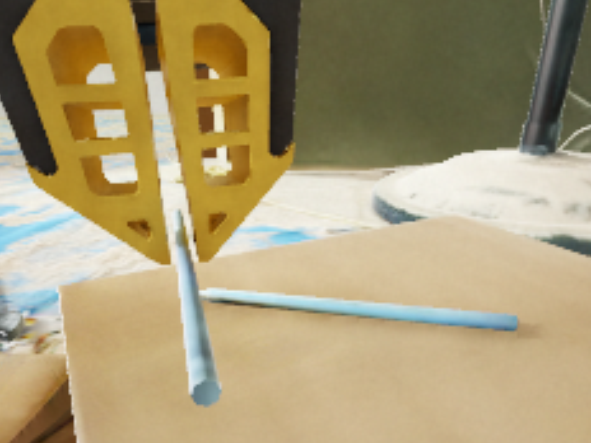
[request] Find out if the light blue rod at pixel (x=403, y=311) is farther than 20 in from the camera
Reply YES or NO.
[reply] NO.
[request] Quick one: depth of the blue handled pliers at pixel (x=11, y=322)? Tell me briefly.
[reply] The depth is 13.1 in.
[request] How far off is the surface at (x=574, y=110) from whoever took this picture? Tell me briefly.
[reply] It's roughly 33.0 in from the lens.
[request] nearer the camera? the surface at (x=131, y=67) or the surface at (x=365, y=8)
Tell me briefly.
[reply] The surface at (x=131, y=67) is nearer.
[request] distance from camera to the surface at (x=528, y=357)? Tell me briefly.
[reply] About 7.2 in.
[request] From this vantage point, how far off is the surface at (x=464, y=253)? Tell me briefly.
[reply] About 11.9 in.
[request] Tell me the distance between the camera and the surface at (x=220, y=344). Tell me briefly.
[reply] That's 7.8 in.
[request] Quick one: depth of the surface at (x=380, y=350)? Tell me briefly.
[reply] Roughly 7.5 in.
